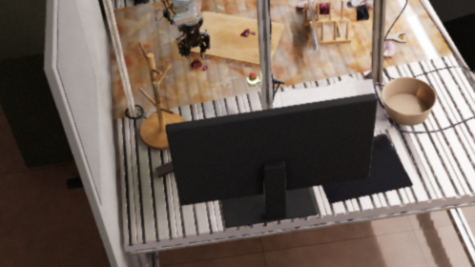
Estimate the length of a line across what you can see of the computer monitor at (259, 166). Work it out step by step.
Real size ≈ 53.6 cm
Edge pixels: (175, 179), (371, 150)
Size in the image = √((371 - 175)² + (179 - 150)²) = 198 px
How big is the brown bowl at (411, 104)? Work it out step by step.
Real size ≈ 16.1 cm
Edge pixels: (383, 101), (435, 101)
Size in the image = 435 - 383 = 52 px
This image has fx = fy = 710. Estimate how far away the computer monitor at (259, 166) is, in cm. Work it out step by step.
Distance from the camera = focal length × real size / size in the image = 710 × 53.6 / 198 = 192.2 cm
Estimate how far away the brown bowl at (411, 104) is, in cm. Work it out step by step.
Distance from the camera = focal length × real size / size in the image = 710 × 16.1 / 52 = 219.8 cm
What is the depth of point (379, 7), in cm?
217.7
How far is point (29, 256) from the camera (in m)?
2.989
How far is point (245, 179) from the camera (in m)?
1.962
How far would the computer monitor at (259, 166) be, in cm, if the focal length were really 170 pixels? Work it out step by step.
Distance from the camera = focal length × real size / size in the image = 170 × 53.6 / 198 = 46.0 cm
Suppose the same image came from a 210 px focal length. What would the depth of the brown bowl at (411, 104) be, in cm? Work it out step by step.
Distance from the camera = focal length × real size / size in the image = 210 × 16.1 / 52 = 65.0 cm
